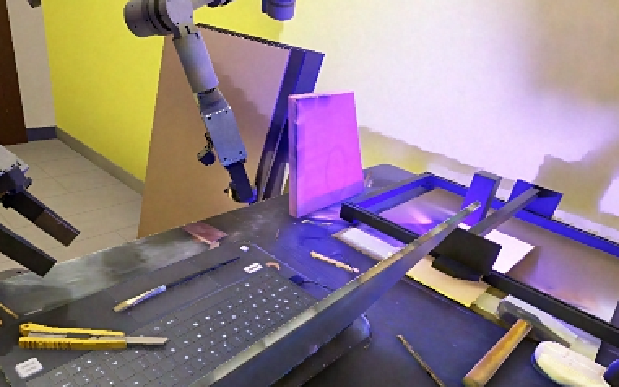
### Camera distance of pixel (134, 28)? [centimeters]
It's about 67.4 centimetres away.

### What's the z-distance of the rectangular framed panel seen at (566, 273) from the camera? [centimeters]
85.2 centimetres.

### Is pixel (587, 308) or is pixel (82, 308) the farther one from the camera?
Farther: pixel (587, 308)

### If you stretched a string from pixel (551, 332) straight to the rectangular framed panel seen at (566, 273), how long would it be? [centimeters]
27.8 centimetres

